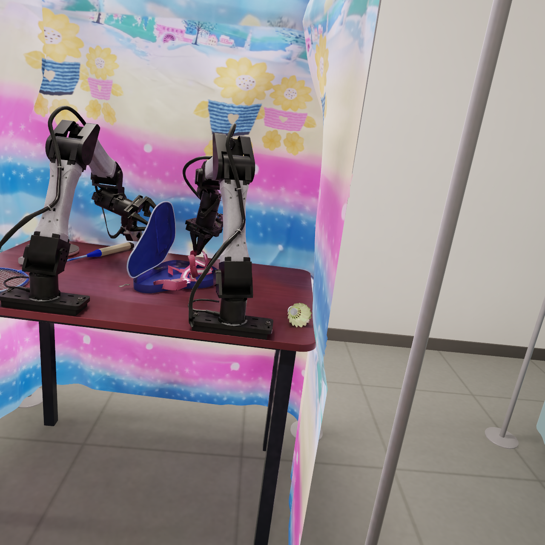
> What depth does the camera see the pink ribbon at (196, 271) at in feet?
4.5 ft
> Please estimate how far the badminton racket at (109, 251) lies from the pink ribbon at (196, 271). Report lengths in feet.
1.2 ft
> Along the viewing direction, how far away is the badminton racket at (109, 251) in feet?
5.0 ft
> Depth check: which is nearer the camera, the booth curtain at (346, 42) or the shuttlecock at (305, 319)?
the booth curtain
